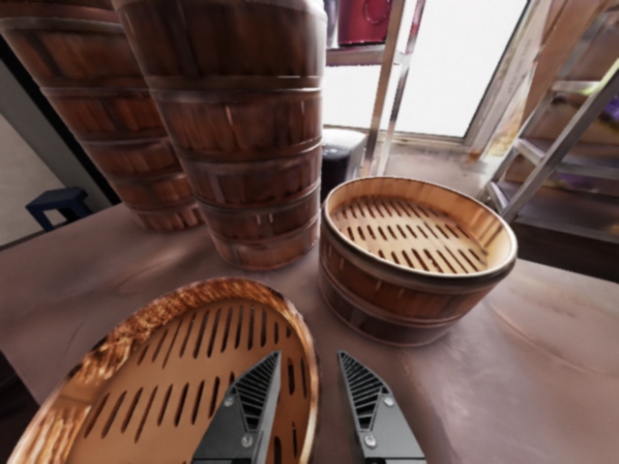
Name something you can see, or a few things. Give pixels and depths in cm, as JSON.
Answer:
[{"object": "basket", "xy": [443, 298], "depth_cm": 16.2}, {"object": "steel shelf rack", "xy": [554, 203], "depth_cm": 60.2}]

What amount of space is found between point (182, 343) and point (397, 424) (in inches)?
8.56

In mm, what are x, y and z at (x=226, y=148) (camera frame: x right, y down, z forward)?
(-87, -88, 198)

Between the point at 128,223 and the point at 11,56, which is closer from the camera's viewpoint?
the point at 128,223

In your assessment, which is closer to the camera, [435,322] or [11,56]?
[435,322]

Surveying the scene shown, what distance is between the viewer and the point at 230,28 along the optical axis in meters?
0.146

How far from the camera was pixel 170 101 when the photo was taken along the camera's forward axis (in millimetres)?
180

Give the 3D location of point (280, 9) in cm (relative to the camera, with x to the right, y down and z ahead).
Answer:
(-2.3, -18.0, 15.1)

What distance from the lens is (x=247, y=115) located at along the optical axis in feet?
0.596

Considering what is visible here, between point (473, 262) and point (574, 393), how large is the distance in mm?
162

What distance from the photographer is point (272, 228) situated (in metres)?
0.271

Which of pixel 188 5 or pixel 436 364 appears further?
pixel 436 364

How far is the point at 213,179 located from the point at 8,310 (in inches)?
14.29

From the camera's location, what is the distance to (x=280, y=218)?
0.267 metres

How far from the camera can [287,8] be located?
154 millimetres

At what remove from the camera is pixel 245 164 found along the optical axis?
0.209 metres

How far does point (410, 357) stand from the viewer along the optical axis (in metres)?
0.222

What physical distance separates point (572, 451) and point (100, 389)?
426mm
